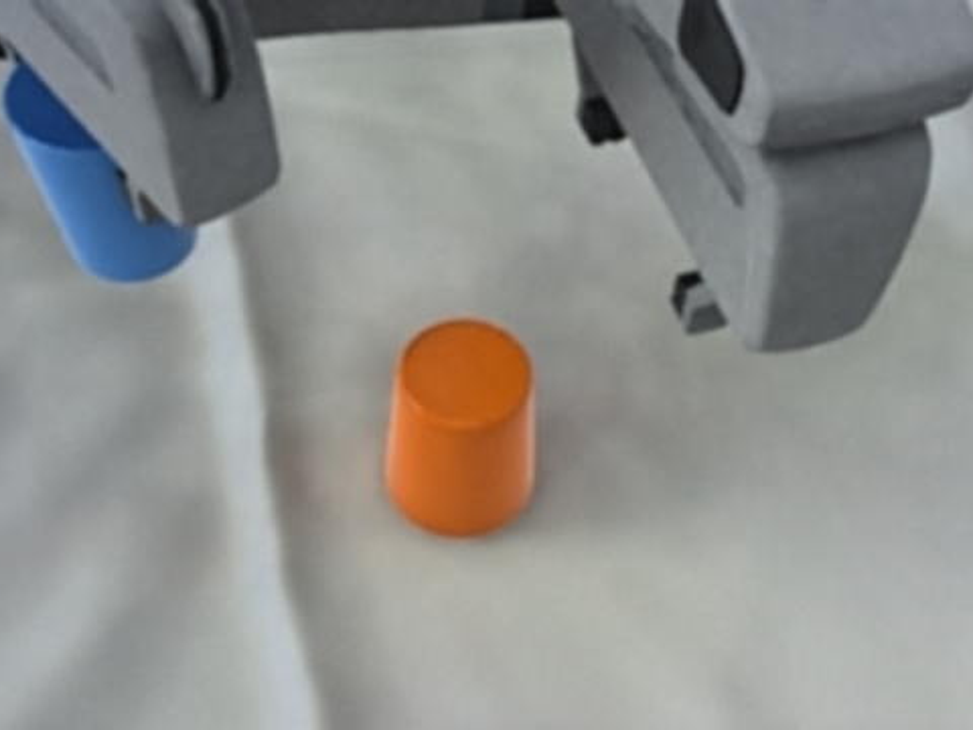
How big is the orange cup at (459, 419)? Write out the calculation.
Actual size ~ 9.5 cm
Edges: (459, 318), (459, 538)
Apparent size = 538 - 318 = 220 px
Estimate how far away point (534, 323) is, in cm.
60.4
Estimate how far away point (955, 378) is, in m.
0.60
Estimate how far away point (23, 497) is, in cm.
53.3
